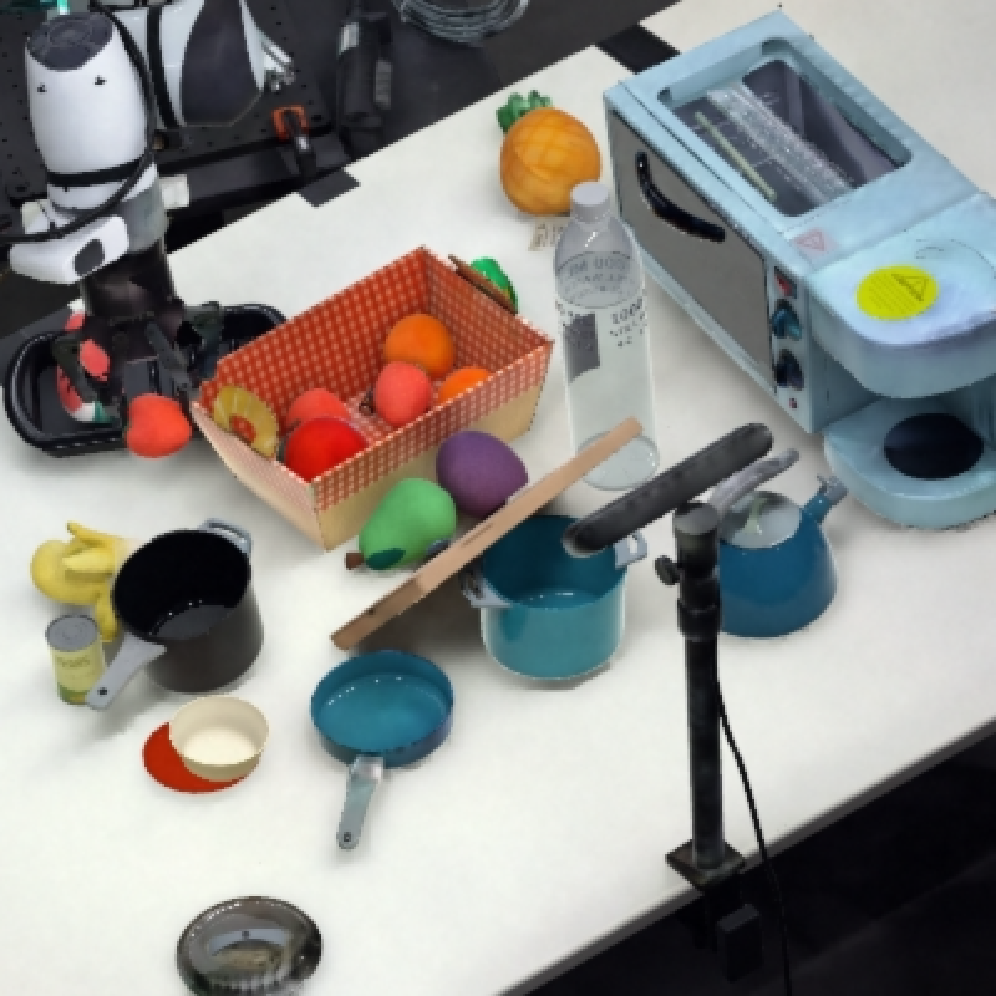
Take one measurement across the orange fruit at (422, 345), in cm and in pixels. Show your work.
Real span: about 5.7 cm
Edges: (388, 334), (452, 355)
Apparent span = sqrt((452 - 388)^2 + (355 - 334)^2) = 67 px
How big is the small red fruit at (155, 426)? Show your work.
Real span: about 5.2 cm
Edges: (127, 422), (191, 432)
Apparent span = sqrt((191 - 127)^2 + (432 - 422)^2) = 65 px
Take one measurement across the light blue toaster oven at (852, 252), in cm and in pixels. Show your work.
Real span: about 25.0 cm
Edges: (736, 360), (950, 162)
Apparent span = sqrt((950 - 736)^2 + (360 - 162)^2) = 292 px
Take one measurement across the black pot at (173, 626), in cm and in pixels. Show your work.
Real span: about 13.0 cm
Edges: (153, 538), (181, 694)
Apparent span = sqrt((181 - 153)^2 + (694 - 538)^2) = 158 px
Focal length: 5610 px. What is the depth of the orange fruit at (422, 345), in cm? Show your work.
Distance = focal length * real span / apparent span = 5610 * 5.7 / 67 = 477.3 cm
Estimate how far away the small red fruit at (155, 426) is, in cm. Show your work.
Distance = focal length * real span / apparent span = 5610 * 5.2 / 65 = 448.8 cm
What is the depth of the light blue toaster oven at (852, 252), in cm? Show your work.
Distance = focal length * real span / apparent span = 5610 * 25.0 / 292 = 480.3 cm
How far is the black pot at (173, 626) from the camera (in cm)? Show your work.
Distance = focal length * real span / apparent span = 5610 * 13.0 / 158 = 461.6 cm
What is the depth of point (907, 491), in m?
4.55
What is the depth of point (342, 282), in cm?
490.6
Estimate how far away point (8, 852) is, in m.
4.43
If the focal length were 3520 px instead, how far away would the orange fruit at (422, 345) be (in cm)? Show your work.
Distance = focal length * real span / apparent span = 3520 * 5.7 / 67 = 299.5 cm
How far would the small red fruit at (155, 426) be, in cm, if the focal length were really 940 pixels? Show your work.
Distance = focal length * real span / apparent span = 940 * 5.2 / 65 = 75.2 cm
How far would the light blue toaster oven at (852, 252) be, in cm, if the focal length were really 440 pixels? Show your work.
Distance = focal length * real span / apparent span = 440 * 25.0 / 292 = 37.7 cm
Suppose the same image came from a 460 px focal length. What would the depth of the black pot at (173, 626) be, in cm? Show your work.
Distance = focal length * real span / apparent span = 460 * 13.0 / 158 = 37.8 cm
